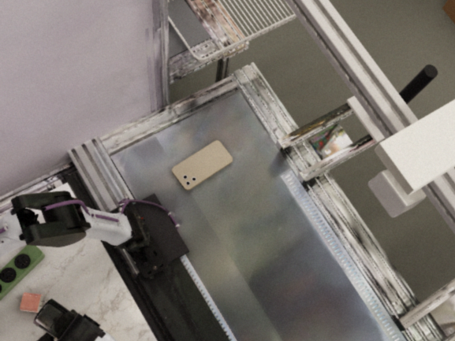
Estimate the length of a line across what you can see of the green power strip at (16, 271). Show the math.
Actual size ≈ 5.2 cm
Edges: (8, 263), (23, 278)
Size in the image = √((23 − 8)² + (278 − 263)²) = 21 px
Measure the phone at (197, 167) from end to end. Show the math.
Actual size ≈ 16.0 cm
Edges: (178, 180), (226, 149)
Size in the image = √((226 − 178)² + (180 − 149)²) = 57 px
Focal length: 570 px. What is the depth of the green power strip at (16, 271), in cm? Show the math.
Distance from the camera = focal length × actual size ÷ size in the image = 570 × 5.2 ÷ 21 = 141.1 cm
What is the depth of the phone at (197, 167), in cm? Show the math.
Distance from the camera = focal length × actual size ÷ size in the image = 570 × 16.0 ÷ 57 = 160.0 cm
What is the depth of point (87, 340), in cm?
103.5
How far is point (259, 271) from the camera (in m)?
1.489
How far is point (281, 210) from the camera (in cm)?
155.0
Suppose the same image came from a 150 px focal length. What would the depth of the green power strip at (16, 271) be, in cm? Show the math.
Distance from the camera = focal length × actual size ÷ size in the image = 150 × 5.2 ÷ 21 = 37.1 cm
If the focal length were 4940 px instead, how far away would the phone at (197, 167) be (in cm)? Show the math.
Distance from the camera = focal length × actual size ÷ size in the image = 4940 × 16.0 ÷ 57 = 1386.7 cm
